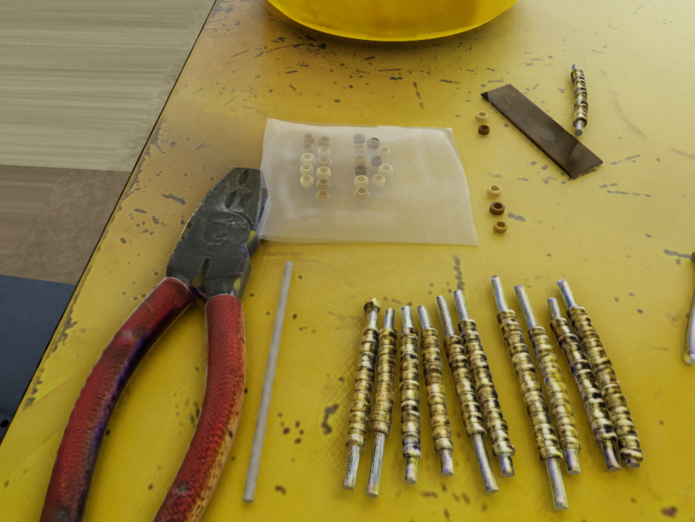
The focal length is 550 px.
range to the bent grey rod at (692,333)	21 centimetres
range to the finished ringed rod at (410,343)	20 centimetres
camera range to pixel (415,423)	18 centimetres
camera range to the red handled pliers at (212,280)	21 centimetres
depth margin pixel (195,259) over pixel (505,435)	4 centimetres
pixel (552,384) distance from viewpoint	19 centimetres
